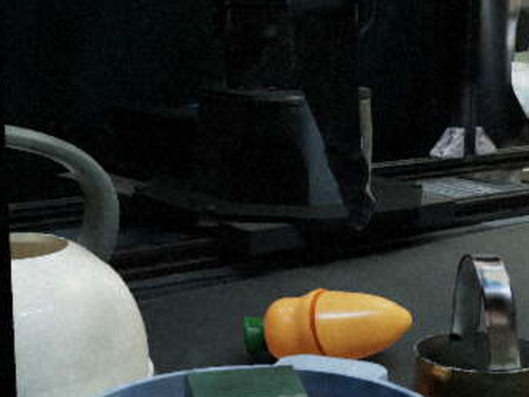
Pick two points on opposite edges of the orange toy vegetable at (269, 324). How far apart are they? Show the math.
Real size ≈ 3.7 cm
Edges: (242, 326), (315, 323)
Apparent size = √((315 - 242)² + (326 - 323)²) = 73 px
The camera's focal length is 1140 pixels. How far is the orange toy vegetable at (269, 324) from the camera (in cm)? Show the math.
Depth = focal length × real size / apparent size = 1140 × 3.7 / 73 = 57.8 cm
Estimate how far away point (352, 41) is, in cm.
32.9
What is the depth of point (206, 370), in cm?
38.3
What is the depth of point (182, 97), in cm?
102.3
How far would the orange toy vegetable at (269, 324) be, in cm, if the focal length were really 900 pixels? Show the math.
Depth = focal length × real size / apparent size = 900 × 3.7 / 73 = 45.6 cm
